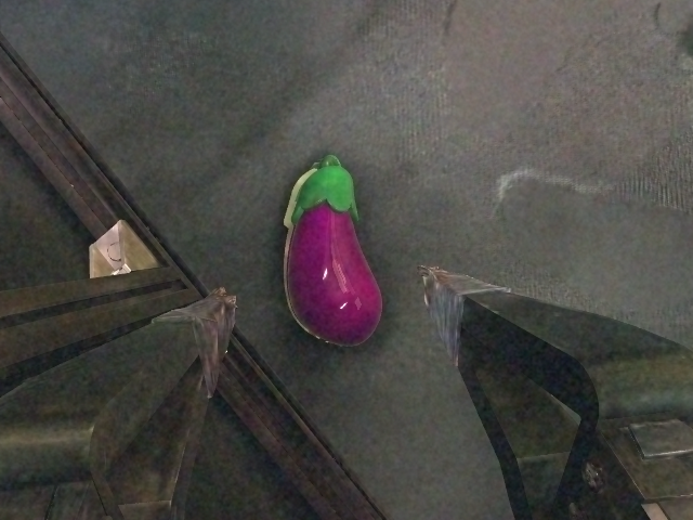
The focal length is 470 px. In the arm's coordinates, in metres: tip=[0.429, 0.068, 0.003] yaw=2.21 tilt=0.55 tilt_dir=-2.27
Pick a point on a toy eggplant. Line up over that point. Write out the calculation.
Toy eggplant: pixel (322, 262)
Spot straight below the gripper: (339, 276)
Offset right in the image ≈ -0.007 m
Offset up in the image ≈ 0.006 m
Image right, in the arm's axes = (cos(yaw), sin(yaw)) = (cos(2.21), sin(2.21)) = (-0.597, 0.803)
Image up, in the arm's axes = (-sin(yaw), cos(yaw)) = (-0.803, -0.597)
Move = offset right × image right + offset up × image up = -0.007 × (-0.597, 0.803) + 0.006 × (-0.803, -0.597) = (-0.001, -0.009) m
New position = tip + move = (0.429, 0.068) + (-0.001, -0.009) = (0.428, 0.059) m
Length of the move = √((-0.001)² + (-0.009)²) = 0.009 m
Lined up before moving (within 0.02 m)? 0.009 < 0.02, so yes
